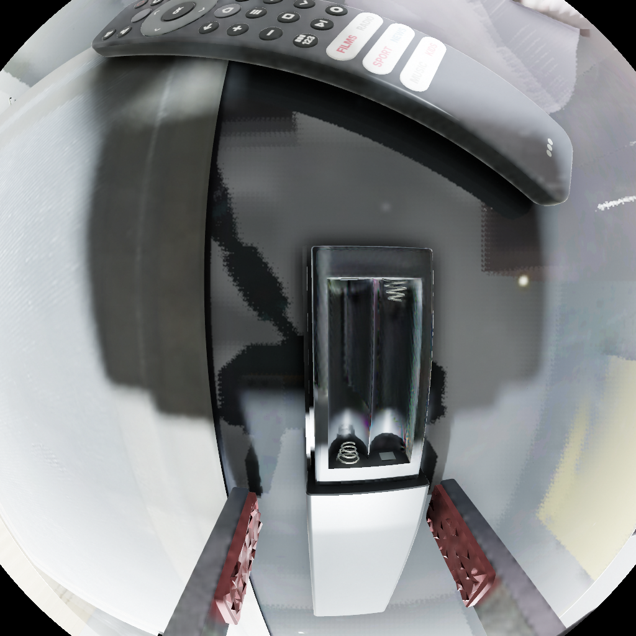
depth from camera for the large remote near (461, 82)
Answer in a sentence.
It's 5.3 centimetres away.

how far apart pixel (268, 534) and the large remote near (461, 82)
Answer in a sentence.
That's roughly 16.9 centimetres.

Any idea how far pixel (41, 268) is from pixel (296, 425)? Tell me briefly.
About 12.0 centimetres apart.

Estimate the camera's range to pixel (296, 425). Tell me briefly.
Close to 7.9 centimetres.

distance from camera to pixel (252, 499)? Tell me briefly.
6.8 centimetres from the camera.

How far is pixel (182, 415) from where the picture was taken? Tell me briefly.
About 7.6 centimetres from the camera.

Looking at this photo, what's the depth of pixel (268, 534)? Answer in a sentence.
The camera is 8.4 centimetres from pixel (268, 534).

Where along the depth axis is pixel (41, 268), counting from the camera? Answer in a sentence.
It's about 7.2 centimetres away.

